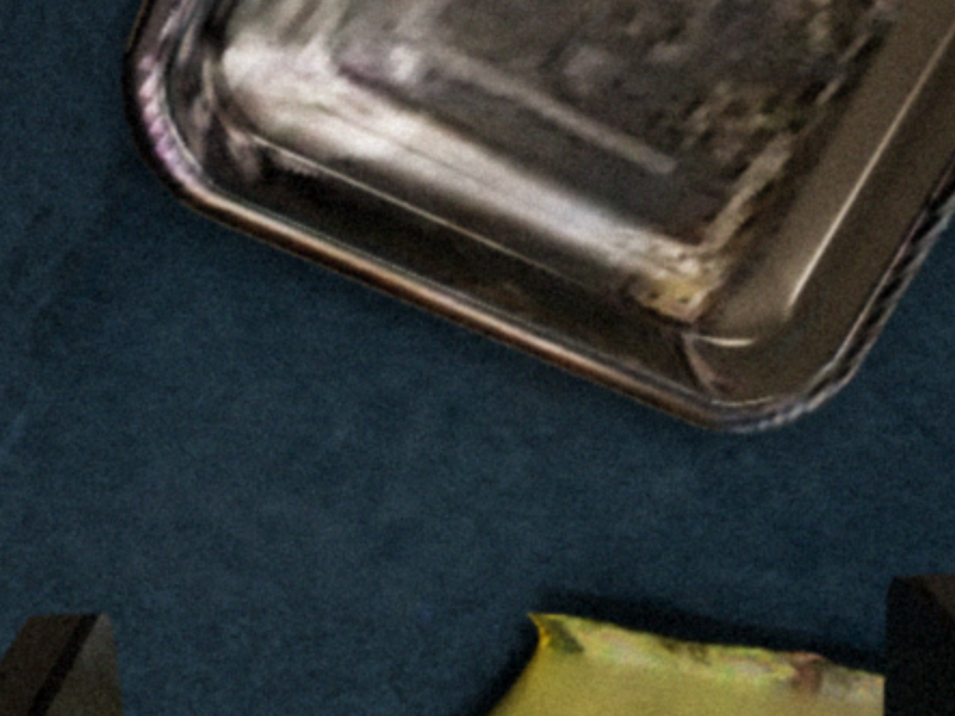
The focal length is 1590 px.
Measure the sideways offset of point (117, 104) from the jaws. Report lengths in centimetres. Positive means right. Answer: -8.1
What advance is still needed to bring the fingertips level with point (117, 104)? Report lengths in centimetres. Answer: 24.1
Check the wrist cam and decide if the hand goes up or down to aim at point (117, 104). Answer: up
